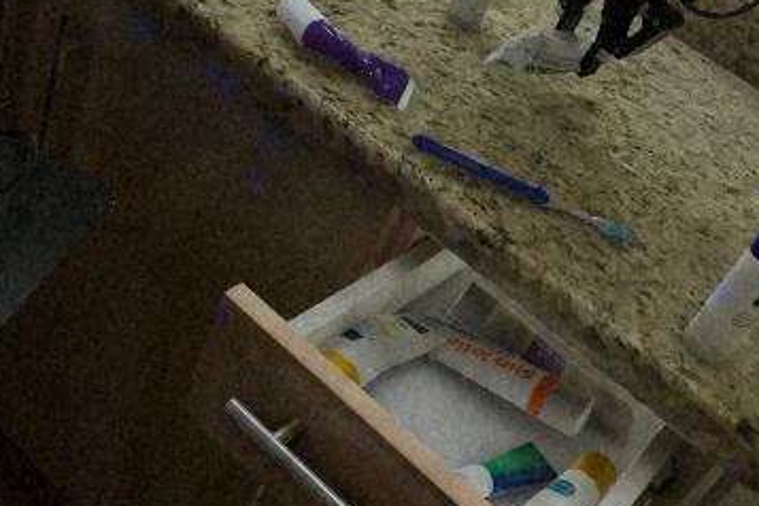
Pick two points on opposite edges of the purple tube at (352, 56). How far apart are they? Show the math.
Physical span ≈ 10.3 cm
Edge pixels: (306, 26), (411, 95)
Span in pixels = √((411 − 306)² + (95 − 26)²) = 126 px
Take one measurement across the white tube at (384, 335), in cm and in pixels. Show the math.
Physical span ≈ 4.1 cm
Edge pixels: (374, 314), (399, 363)
Span in pixels = √((399 − 374)² + (363 − 314)²) = 55 px
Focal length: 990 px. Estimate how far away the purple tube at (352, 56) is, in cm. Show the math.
Depth = focal length × physical span ÷ span in pixels = 990 × 10.3 ÷ 126 = 80.9 cm
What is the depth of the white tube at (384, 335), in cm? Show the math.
Depth = focal length × physical span ÷ span in pixels = 990 × 4.1 ÷ 55 = 73.8 cm
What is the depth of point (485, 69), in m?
0.911
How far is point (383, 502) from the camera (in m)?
0.607
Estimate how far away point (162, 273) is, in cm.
100.6
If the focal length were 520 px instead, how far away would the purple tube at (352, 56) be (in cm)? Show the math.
Depth = focal length × physical span ÷ span in pixels = 520 × 10.3 ÷ 126 = 42.5 cm
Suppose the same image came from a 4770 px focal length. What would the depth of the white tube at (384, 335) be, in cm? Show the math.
Depth = focal length × physical span ÷ span in pixels = 4770 × 4.1 ÷ 55 = 355.6 cm
